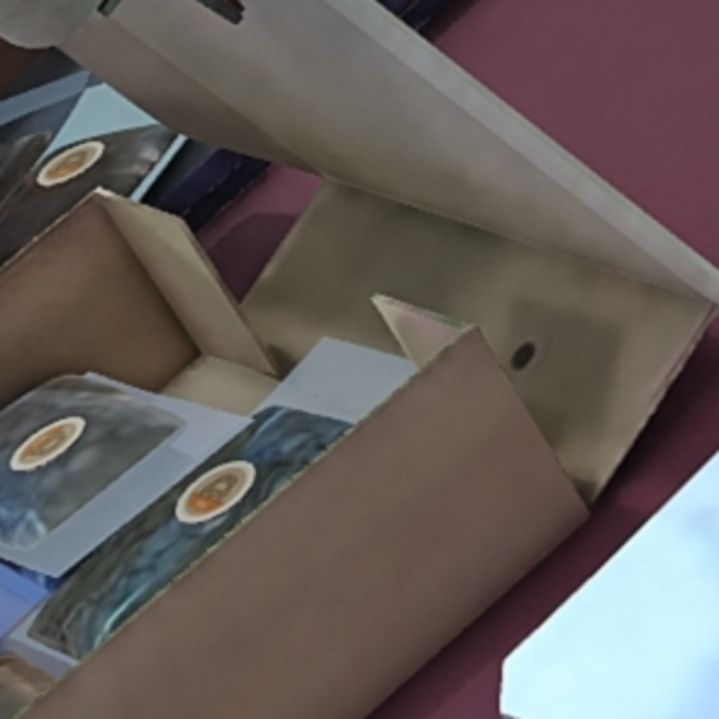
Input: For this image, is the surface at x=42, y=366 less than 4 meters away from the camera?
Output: yes
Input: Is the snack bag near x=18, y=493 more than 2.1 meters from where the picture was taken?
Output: no
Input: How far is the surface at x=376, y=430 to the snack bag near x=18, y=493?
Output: 0.23 meters
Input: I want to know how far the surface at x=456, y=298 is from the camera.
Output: 1.54 meters
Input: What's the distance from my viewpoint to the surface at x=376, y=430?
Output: 1.34 meters
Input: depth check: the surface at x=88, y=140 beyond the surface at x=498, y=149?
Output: yes
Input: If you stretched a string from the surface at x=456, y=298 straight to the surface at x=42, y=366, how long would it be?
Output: 0.19 meters
